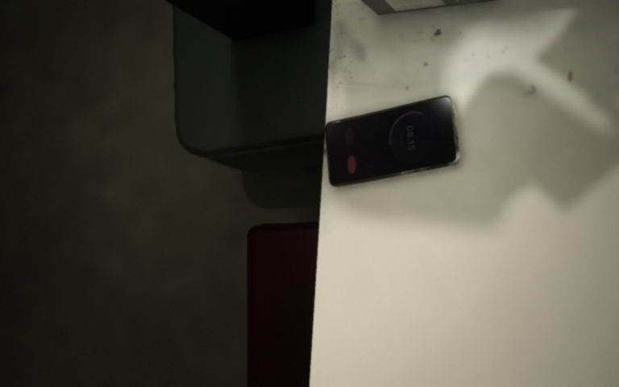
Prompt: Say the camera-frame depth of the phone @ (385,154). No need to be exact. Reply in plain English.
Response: Seen from the camera, the phone @ (385,154) lies at a depth of 114 cm.

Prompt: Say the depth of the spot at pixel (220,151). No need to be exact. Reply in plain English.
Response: The distance between the camera and the spot at pixel (220,151) comes out to 179 cm.

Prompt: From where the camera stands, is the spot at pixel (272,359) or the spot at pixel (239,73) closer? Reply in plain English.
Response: Between the spot at pixel (272,359) and the spot at pixel (239,73), the one more in the foreground is the spot at pixel (272,359).

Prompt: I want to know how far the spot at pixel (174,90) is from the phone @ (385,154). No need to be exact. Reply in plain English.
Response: A string stretched from the spot at pixel (174,90) to the phone @ (385,154) would measure 80 cm.

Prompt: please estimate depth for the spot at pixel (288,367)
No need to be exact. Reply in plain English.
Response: In camera coordinates, the spot at pixel (288,367) has a depth of 152 cm.

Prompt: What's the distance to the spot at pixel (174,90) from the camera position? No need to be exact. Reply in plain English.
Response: The range from the camera to the spot at pixel (174,90) is 185 cm.

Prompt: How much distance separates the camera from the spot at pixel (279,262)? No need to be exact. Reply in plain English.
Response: The image puts the spot at pixel (279,262) at a depth of 155 cm.

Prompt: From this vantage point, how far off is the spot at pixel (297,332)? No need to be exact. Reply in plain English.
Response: From the viewpoint of this photo, the spot at pixel (297,332) is 152 cm away.

